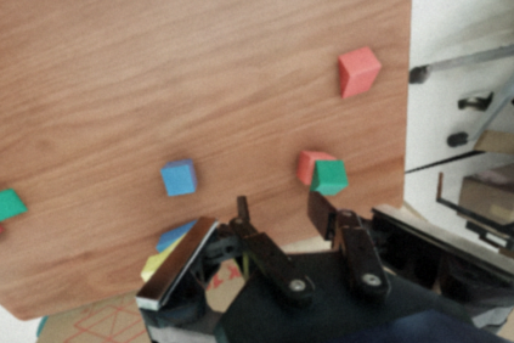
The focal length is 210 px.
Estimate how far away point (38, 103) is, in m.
0.210
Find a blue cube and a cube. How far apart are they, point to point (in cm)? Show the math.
Blue cube: at (175, 174), depth ≈ 21.9 cm
Cube: at (301, 173), depth ≈ 24.0 cm
Gap in the image plane ≈ 13.5 cm
Depth gap = 24.0 - 21.9 = 2.1 cm
Straight-line distance = √(gap in the image plane² + depth gap²) = √(13.5² + 2.1²) = 13.7 cm
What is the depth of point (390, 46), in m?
0.208
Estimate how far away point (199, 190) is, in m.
0.259
